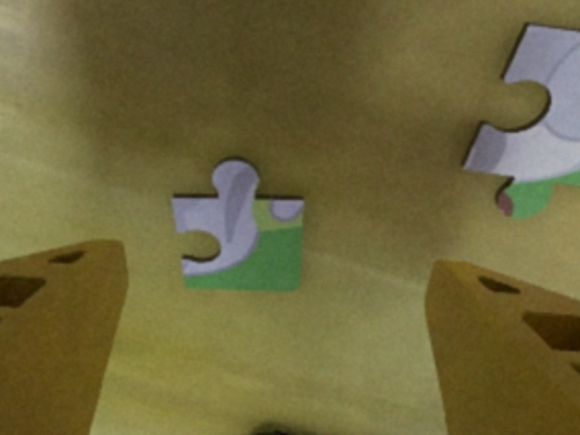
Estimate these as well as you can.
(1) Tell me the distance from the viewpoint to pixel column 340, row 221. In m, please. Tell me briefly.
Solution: The camera is separated from pixel column 340, row 221 by 0.156 m.
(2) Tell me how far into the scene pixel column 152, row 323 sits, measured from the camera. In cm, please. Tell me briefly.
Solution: Pixel column 152, row 323 sits 19.0 cm from the camera.
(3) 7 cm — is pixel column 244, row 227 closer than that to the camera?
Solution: no
